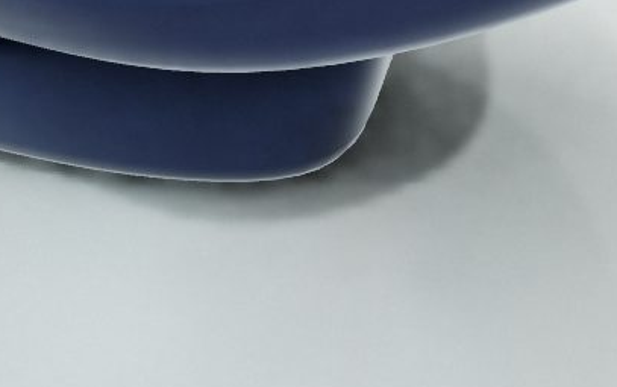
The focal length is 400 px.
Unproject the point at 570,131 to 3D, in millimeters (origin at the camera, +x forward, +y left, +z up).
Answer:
(103, -70, 17)

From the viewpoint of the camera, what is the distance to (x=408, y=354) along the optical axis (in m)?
0.067

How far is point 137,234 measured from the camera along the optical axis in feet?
0.254

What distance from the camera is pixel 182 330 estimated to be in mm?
68

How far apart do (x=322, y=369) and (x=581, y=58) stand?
5.06 inches

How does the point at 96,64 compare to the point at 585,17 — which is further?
the point at 585,17

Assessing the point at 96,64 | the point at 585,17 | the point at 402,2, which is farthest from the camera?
the point at 585,17

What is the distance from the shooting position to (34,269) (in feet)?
0.237

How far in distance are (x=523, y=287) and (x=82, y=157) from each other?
8.4 centimetres

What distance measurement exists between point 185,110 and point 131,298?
3.3cm

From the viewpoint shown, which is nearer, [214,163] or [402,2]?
[402,2]

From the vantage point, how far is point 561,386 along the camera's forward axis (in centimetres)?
6.6

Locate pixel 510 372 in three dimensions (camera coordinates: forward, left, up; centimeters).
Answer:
(6.7, -3.2, -2.8)

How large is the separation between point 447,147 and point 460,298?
0.038m

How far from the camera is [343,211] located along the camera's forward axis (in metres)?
0.083

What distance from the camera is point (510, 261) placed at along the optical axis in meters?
0.079

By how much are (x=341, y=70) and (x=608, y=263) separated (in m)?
0.066

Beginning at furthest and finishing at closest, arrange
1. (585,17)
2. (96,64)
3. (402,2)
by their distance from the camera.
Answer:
1. (585,17)
2. (96,64)
3. (402,2)

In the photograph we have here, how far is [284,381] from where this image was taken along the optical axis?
64 millimetres

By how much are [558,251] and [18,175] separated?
0.110 metres

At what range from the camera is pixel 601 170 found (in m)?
0.095

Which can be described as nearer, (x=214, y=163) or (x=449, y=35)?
(x=449, y=35)

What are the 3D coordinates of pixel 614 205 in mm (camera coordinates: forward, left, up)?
(89, -69, -2)
